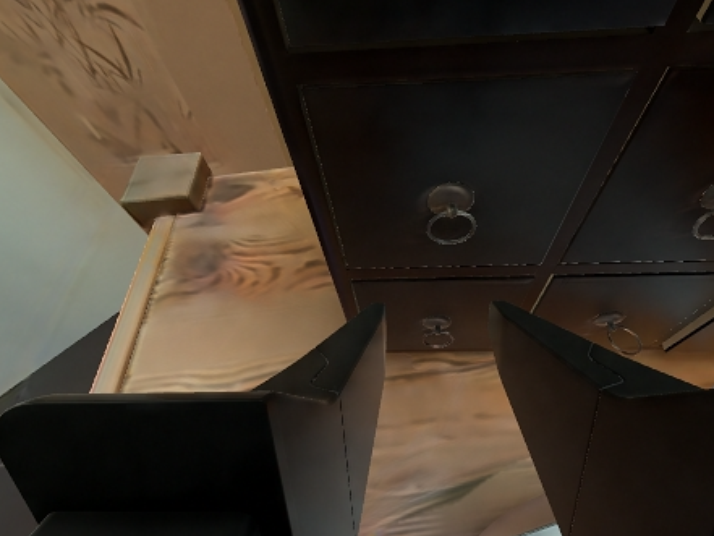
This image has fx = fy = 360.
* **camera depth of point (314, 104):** 0.102 metres
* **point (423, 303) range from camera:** 0.190 metres
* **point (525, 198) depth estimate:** 0.124 metres
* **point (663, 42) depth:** 0.081 metres
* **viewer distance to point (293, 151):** 0.118 metres
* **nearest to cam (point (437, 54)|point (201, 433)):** point (201, 433)
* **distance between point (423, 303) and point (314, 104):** 0.119 metres
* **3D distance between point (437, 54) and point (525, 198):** 0.061 metres
